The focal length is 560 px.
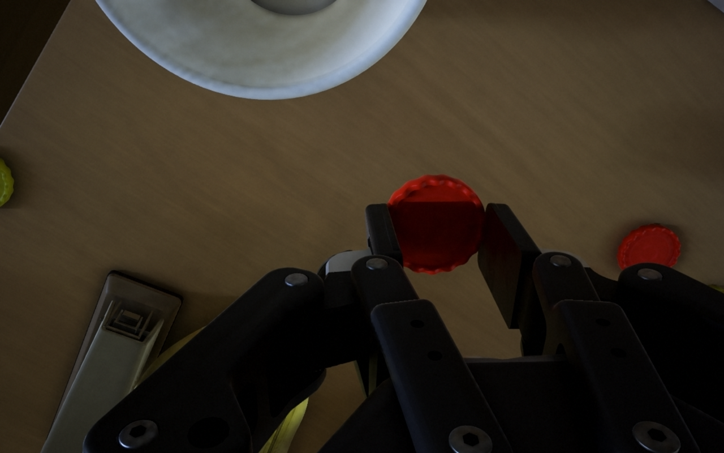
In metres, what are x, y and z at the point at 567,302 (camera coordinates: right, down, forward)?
(0.039, 0.014, 0.105)

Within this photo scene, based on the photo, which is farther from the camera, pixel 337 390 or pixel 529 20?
pixel 337 390

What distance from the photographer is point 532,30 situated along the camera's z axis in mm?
250

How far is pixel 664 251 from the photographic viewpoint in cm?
29.8

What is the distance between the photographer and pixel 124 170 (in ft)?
0.882

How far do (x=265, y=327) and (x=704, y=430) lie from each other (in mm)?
74

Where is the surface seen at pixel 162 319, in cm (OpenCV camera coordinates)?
(-10.3, 4.8, 28.7)

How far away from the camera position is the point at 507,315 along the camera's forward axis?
0.147 meters

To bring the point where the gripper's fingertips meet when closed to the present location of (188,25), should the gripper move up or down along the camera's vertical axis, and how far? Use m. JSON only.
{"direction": "up", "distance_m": 0.061}

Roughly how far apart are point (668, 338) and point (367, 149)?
169 millimetres

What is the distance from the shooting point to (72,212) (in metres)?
0.277

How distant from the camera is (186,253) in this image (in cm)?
28.9

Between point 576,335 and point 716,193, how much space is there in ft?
0.806

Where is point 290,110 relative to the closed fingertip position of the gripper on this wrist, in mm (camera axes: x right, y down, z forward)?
(-55, -55, 86)

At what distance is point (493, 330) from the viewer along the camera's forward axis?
31.9 centimetres

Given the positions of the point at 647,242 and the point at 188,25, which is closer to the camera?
the point at 188,25

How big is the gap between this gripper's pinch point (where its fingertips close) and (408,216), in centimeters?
1.0

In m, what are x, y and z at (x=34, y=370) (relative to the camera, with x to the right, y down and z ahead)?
(-0.185, 0.081, 0.315)

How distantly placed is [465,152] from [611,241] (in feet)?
0.320

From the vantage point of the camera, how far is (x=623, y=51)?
0.841 ft

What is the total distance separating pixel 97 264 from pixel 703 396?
27.2cm

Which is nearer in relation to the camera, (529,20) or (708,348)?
(708,348)

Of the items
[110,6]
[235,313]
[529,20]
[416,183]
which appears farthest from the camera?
[529,20]

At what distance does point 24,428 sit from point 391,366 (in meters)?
0.333

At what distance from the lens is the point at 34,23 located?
92.0 cm

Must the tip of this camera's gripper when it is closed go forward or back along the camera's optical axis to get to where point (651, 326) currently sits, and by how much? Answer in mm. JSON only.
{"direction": "back", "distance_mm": 52}

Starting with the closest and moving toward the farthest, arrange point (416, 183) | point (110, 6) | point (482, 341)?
point (110, 6) → point (416, 183) → point (482, 341)
